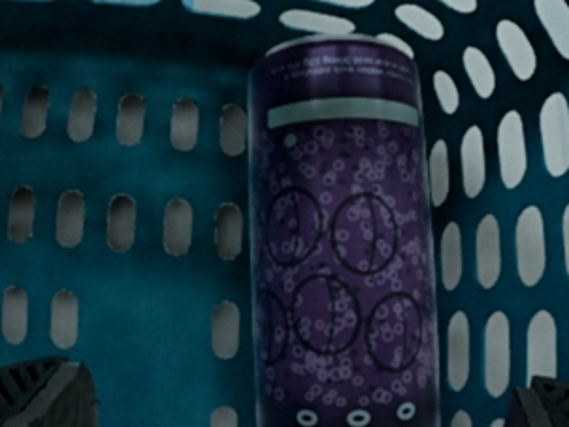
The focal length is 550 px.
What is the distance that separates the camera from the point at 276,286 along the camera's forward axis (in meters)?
0.15

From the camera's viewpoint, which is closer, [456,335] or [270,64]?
[270,64]

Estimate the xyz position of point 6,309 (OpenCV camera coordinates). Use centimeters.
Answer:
(-9.7, 3.6, 17.5)

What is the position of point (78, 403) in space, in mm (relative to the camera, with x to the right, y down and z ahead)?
(-40, 38, 98)

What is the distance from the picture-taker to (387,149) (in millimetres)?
148

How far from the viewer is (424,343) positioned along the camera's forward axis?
148 mm

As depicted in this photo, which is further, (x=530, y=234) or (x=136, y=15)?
(x=530, y=234)

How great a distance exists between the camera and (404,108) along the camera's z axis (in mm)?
154

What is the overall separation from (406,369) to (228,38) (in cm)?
12.8

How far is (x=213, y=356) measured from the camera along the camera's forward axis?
0.610ft

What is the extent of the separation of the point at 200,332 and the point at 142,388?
29 millimetres

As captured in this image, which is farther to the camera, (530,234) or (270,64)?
(530,234)

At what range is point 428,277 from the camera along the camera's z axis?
0.504ft

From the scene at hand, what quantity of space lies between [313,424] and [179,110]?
12.0 cm

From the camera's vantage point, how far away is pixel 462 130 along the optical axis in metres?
0.17

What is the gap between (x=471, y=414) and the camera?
0.530 feet

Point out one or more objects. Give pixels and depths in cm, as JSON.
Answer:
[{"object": "purple can", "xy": [326, 322], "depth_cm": 14.2}]

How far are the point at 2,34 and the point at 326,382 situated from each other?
0.16m
